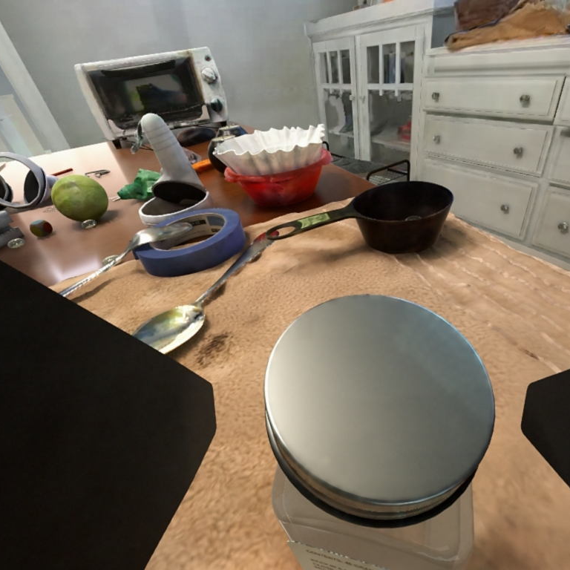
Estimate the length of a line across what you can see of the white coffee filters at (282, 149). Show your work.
True size ≈ 13.0 cm
Edge pixels: (217, 158), (321, 144)
Apparent size = √((321 - 217)² + (158 - 144)²) = 105 px
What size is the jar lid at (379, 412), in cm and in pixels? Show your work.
True size ≈ 3.9 cm
Edge pixels: (268, 358), (480, 461)
Apparent size = √((480 - 268)² + (461 - 358)²) = 236 px
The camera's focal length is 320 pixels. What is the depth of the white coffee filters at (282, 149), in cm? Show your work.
Depth = focal length × true size / apparent size = 320 × 13.0 / 105 = 39.6 cm
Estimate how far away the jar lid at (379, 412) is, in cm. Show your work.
Depth = focal length × true size / apparent size = 320 × 3.9 / 236 = 5.3 cm
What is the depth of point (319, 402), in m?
0.056
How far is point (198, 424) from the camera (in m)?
0.060
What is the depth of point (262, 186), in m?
0.399
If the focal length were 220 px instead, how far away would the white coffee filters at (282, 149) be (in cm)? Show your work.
Depth = focal length × true size / apparent size = 220 × 13.0 / 105 = 27.2 cm
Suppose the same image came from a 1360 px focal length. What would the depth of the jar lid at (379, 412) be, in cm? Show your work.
Depth = focal length × true size / apparent size = 1360 × 3.9 / 236 = 22.5 cm
